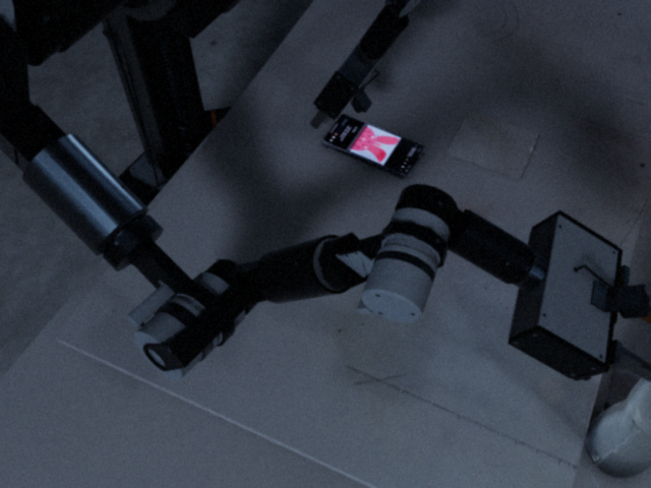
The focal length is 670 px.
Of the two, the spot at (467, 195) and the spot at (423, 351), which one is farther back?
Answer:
The spot at (467, 195).
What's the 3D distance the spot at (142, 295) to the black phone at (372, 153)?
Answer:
450 millimetres.
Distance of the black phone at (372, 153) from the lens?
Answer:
1157 millimetres.
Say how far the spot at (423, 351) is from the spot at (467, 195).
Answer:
298 millimetres.
